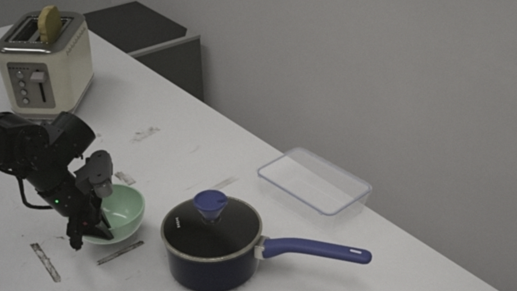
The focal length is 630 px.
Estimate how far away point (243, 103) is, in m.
2.309
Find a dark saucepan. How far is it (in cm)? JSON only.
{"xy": [207, 276], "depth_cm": 101.3}
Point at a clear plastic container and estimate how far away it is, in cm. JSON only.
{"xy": [286, 173], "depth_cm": 122.5}
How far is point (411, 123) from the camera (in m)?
1.716
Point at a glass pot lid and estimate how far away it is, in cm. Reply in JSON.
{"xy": [193, 237], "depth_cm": 101.5}
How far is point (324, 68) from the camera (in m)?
1.900
